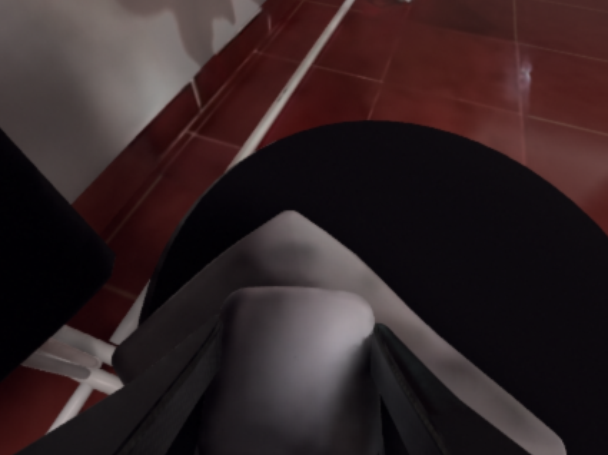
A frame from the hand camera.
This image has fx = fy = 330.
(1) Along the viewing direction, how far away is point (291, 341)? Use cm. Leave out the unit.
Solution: 8.9
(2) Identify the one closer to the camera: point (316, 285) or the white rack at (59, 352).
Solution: point (316, 285)
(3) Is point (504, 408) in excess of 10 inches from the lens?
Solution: No
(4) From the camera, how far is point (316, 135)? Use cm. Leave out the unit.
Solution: 20.7
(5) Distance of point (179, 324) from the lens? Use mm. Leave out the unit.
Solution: 131
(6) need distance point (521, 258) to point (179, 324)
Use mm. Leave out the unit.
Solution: 162
